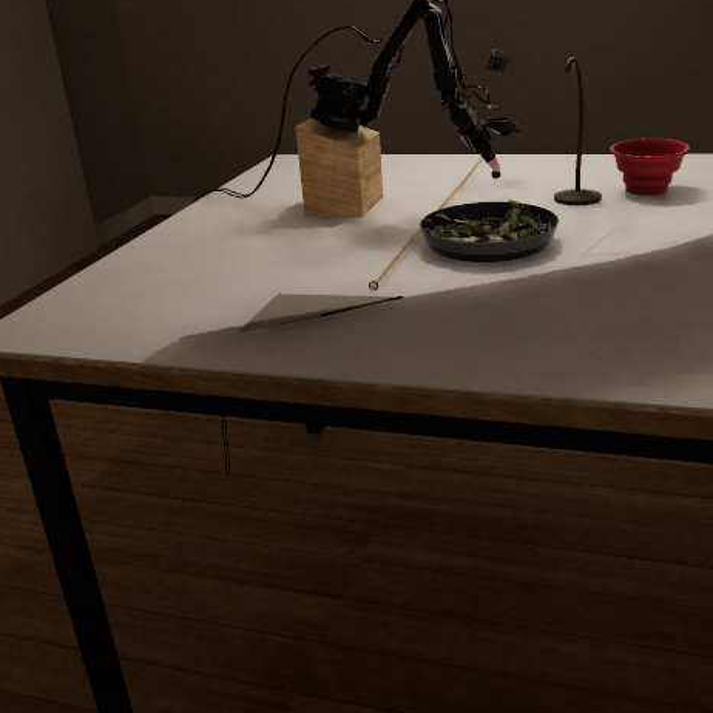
- Please tell me the depth of the red ribbed cup @ (633, 161) as seen from the camera.
- 4.9 ft.
- Tell me the distance between the camera and the spot at (230, 426).
- 7.8 ft.
- Check whether the distance from the camera to the spot at (667, 213) is below 10 ft. Return a boolean.
- True
- Can you estimate how far the spot at (667, 170) is from the red ribbed cup @ (633, 161)?
- 0.2 ft.
